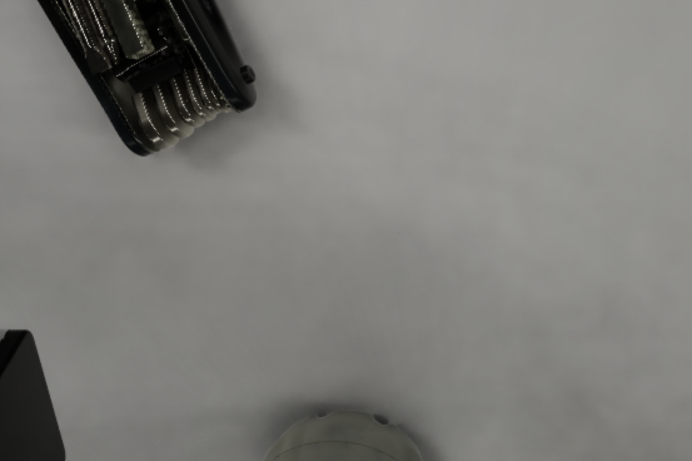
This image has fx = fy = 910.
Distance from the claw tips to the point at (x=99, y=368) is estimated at 26.9 cm.
